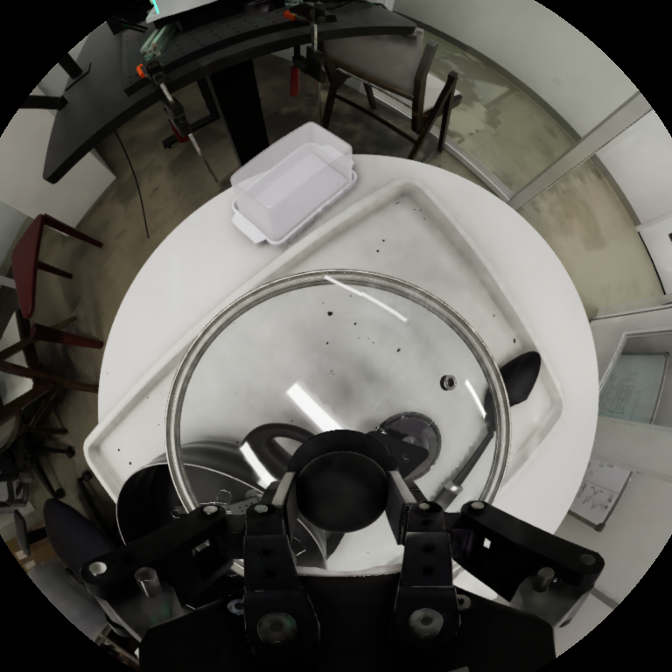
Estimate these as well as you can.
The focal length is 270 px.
Give me the depth of the surface at (199,604). Tell me briefly.
Answer: 18.8 centimetres.
What's the range from the camera to the red stool located at (53,223)? Tell me briefly.
Answer: About 60.7 centimetres.
Is the separation between the surface at (350,95) and the camera under 260 centimetres?
Answer: yes
In terms of distance from the camera, by what margin does the desk chair located at (66,451) exceed the butter dish cover located at (269,205)? Tell me briefly.
Answer: Close to 56.8 centimetres.
When you look at this photo, can you tell me which of the two, the surface at (74,250) or the surface at (278,274), is positioned farther away from the camera that took it? Answer in a sentence.
Answer: The surface at (74,250) is farther.
What's the distance to the surface at (472,280) from the camera position? Answer in a sentence.
Answer: The surface at (472,280) sits about 33.6 centimetres away.
